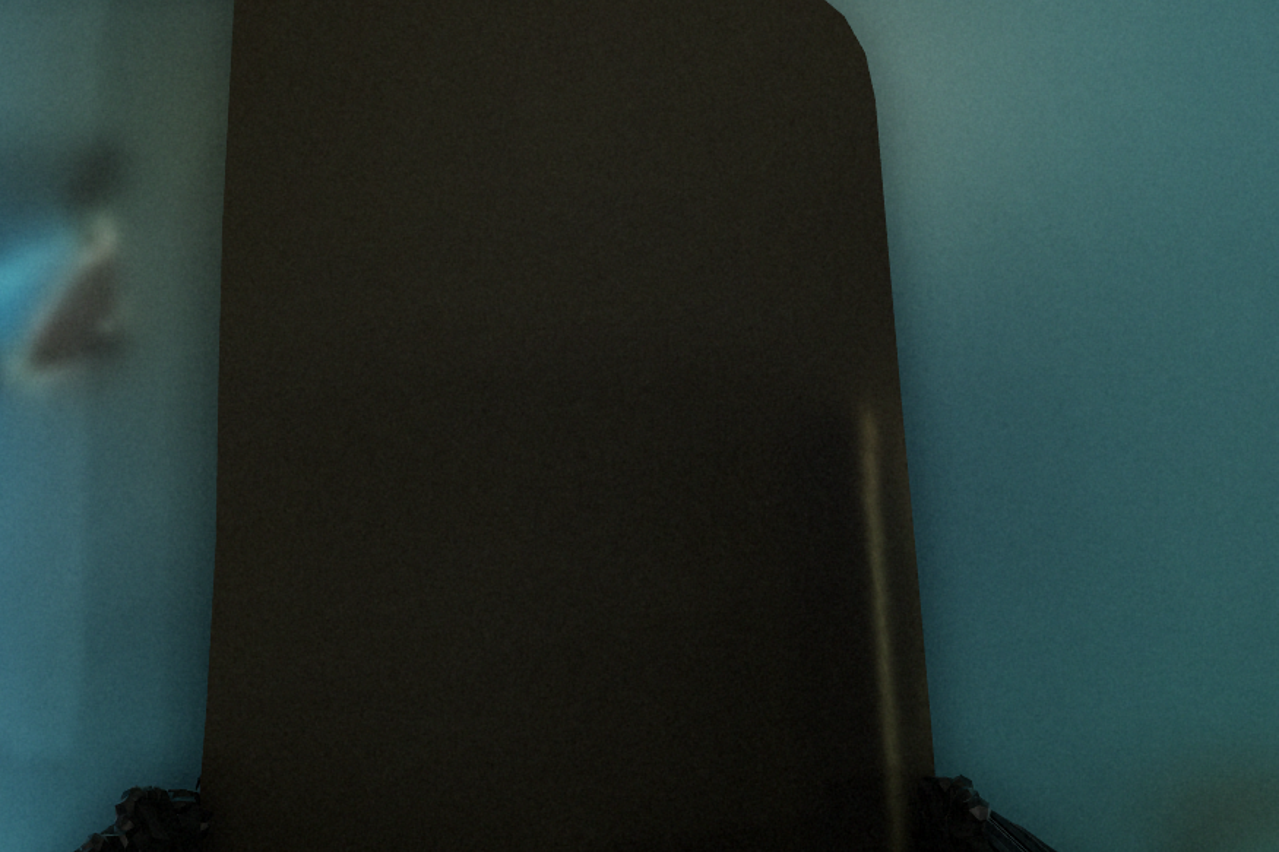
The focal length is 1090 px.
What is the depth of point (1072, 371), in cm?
10.9
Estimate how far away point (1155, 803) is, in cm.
10.3
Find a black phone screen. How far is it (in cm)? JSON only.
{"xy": [633, 509], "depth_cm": 8.9}
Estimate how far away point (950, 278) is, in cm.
11.0
